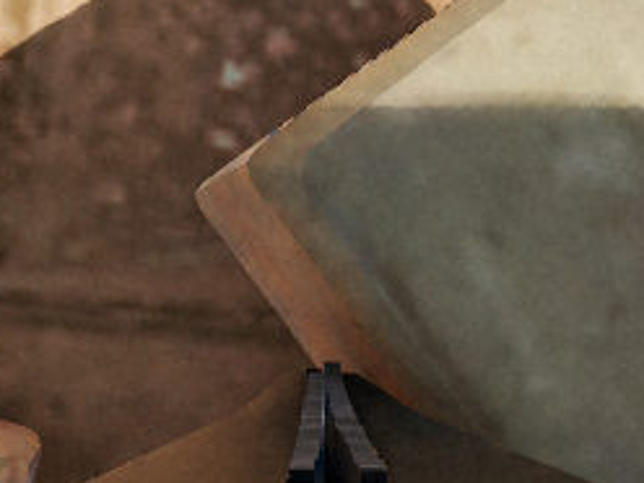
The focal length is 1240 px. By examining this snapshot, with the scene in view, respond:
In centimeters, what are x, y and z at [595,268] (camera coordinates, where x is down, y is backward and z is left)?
(0.4, -16.7, -3.7)

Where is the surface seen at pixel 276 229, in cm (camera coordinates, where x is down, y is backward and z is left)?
(-0.2, -16.7, 0.6)

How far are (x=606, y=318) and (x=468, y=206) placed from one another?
0.024m

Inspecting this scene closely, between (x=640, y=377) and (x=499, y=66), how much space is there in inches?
1.81

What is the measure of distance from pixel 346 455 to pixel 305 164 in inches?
1.77

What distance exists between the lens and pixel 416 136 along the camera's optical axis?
16.3 centimetres

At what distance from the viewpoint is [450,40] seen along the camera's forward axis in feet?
0.540

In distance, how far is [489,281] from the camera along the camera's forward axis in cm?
16.4

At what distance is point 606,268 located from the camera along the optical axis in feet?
0.550

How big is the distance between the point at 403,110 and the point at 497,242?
0.070 ft

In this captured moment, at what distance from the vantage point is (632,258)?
16.9 centimetres

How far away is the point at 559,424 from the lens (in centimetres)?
16.5

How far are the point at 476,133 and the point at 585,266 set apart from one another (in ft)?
0.076

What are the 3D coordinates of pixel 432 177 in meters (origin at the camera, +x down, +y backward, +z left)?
(-0.008, -0.163, -0.014)

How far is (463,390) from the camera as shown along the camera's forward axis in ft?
0.532

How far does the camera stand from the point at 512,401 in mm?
164

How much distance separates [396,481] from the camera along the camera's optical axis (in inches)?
4.46
